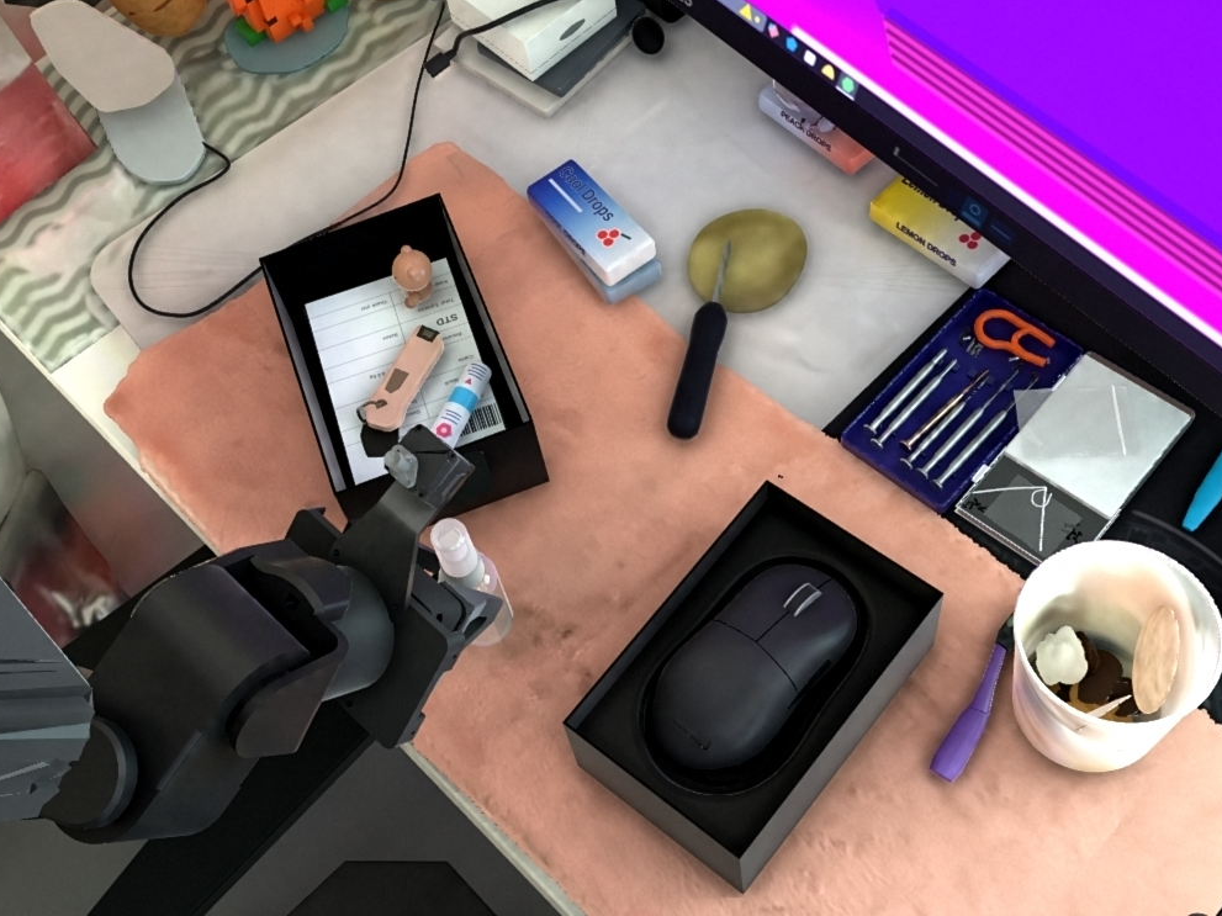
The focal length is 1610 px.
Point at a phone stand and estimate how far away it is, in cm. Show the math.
Position in the image: (154, 152)
Opposite edges: (93, 106), (170, 54)
Span in the image = sqrt((170 - 93)^2 + (106 - 54)^2) = 93 px
Actual span: about 6.3 cm
Depth = focal length * actual span / span in the image = 1610 * 6.3 / 93 = 109.1 cm
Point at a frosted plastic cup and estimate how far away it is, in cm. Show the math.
Position in the image: (1066, 614)
Opposite edges: (1117, 769), (1121, 541)
Span in the image = sqrt((1121 - 1117)^2 + (769 - 541)^2) = 228 px
Actual span: about 11.6 cm
Depth = focal length * actual span / span in the image = 1610 * 11.6 / 228 = 81.9 cm
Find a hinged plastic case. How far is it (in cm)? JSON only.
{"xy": [1036, 518], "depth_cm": 88.1}
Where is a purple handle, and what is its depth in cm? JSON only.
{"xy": [941, 761], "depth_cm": 81.8}
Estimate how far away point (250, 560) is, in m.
0.692
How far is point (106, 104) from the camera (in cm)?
109.6
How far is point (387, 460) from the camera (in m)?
0.677
